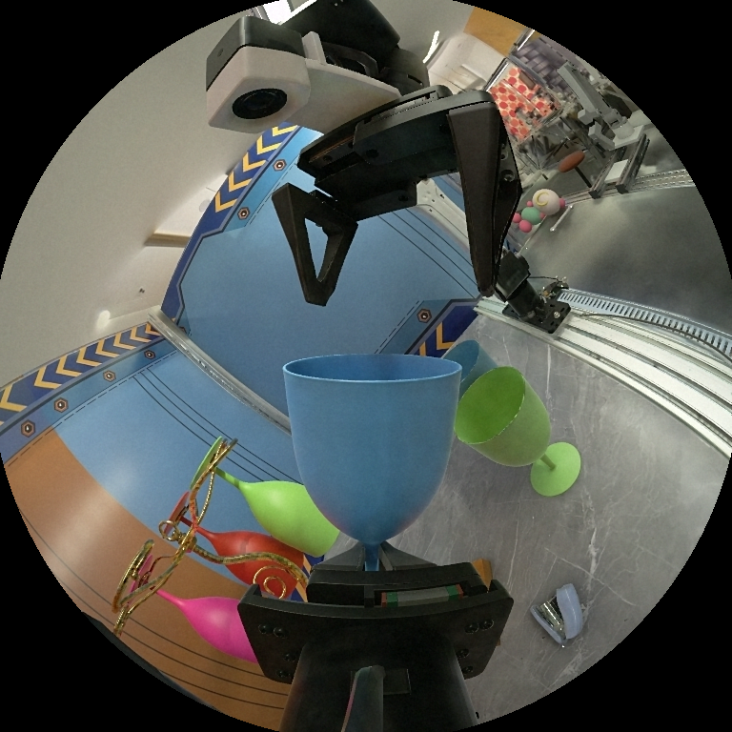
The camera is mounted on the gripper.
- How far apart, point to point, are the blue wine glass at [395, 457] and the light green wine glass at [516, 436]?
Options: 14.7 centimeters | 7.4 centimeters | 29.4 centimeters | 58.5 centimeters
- 14.7 centimeters
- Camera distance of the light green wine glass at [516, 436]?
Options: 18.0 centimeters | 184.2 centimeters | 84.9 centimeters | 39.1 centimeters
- 18.0 centimeters
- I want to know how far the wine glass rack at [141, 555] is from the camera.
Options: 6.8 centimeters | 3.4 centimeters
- 6.8 centimeters
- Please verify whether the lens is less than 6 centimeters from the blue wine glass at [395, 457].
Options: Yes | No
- No
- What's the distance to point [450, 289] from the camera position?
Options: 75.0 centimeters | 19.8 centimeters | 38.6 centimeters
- 75.0 centimeters
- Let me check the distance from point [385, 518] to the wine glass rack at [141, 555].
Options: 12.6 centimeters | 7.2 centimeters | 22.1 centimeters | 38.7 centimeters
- 12.6 centimeters
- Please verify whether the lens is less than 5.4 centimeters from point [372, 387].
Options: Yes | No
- No
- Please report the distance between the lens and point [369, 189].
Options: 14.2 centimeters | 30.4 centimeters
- 14.2 centimeters
